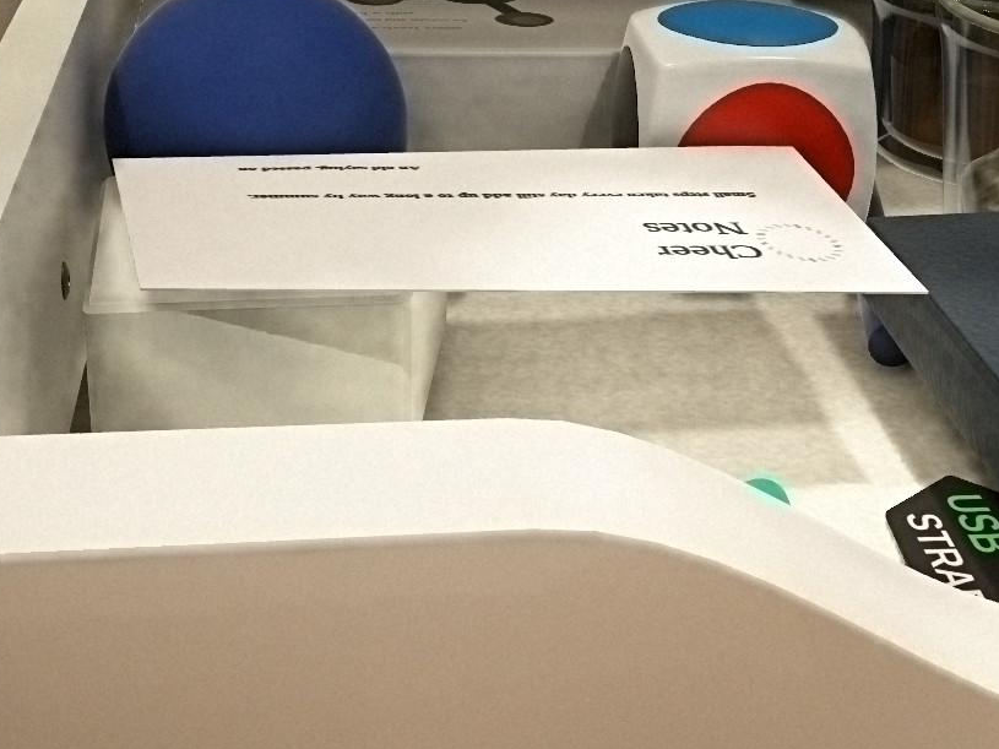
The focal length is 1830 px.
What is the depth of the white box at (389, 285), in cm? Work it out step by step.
Physical span ~ 13.8 cm
Endpoints: (84, 296), (904, 267)
Apparent span = sqrt((904 - 84)**2 + (296 - 267)**2) = 821 px
Distance from the camera = focal length * physical span / apparent span = 1830 * 13.8 / 821 = 30.8 cm
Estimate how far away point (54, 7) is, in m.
0.363
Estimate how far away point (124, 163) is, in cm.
34.6
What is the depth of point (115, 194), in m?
0.342
